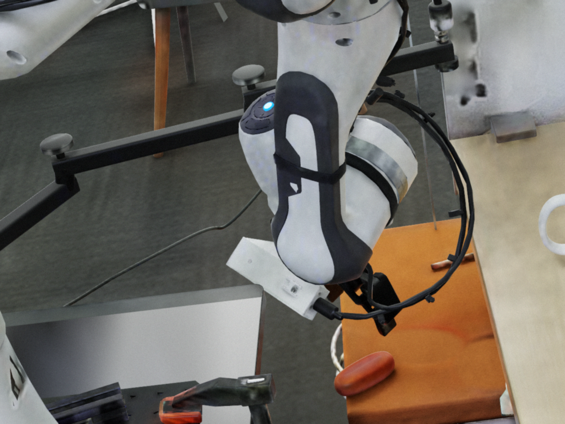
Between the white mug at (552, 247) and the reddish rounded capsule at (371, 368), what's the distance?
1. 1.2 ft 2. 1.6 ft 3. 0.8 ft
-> 1
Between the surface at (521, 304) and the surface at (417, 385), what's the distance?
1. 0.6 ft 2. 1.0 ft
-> 2
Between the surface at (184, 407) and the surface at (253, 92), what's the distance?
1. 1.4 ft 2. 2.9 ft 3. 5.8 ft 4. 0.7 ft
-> 1
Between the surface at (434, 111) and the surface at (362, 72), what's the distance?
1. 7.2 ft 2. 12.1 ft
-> 1
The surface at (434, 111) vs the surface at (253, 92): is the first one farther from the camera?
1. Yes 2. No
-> 1
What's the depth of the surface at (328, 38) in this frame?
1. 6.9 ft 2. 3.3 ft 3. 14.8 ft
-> 2
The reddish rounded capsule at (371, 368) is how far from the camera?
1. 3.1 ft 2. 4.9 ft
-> 2
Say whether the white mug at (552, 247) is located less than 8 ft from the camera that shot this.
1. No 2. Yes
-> 2
